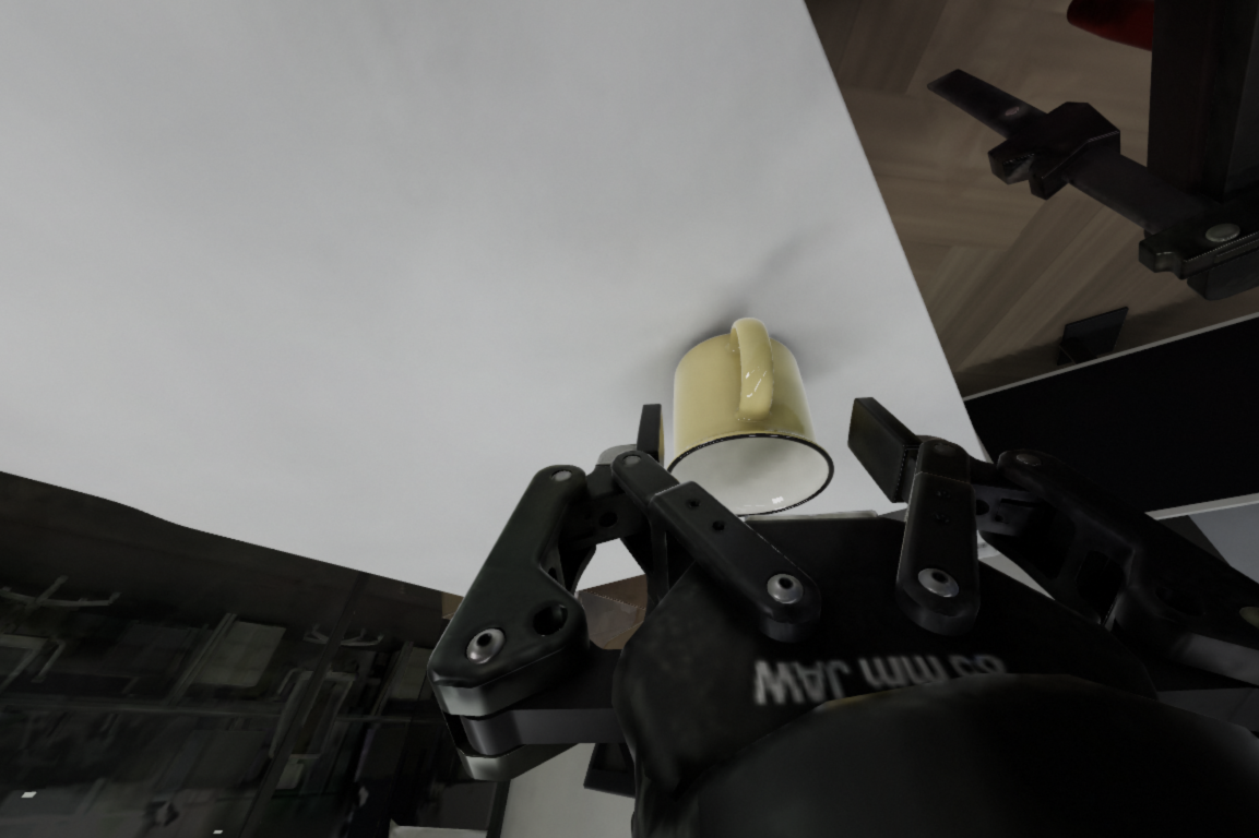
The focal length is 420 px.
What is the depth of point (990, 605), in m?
0.073
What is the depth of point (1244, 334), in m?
1.005
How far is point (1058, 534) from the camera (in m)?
0.106
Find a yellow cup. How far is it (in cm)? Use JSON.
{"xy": [760, 459], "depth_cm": 29.5}
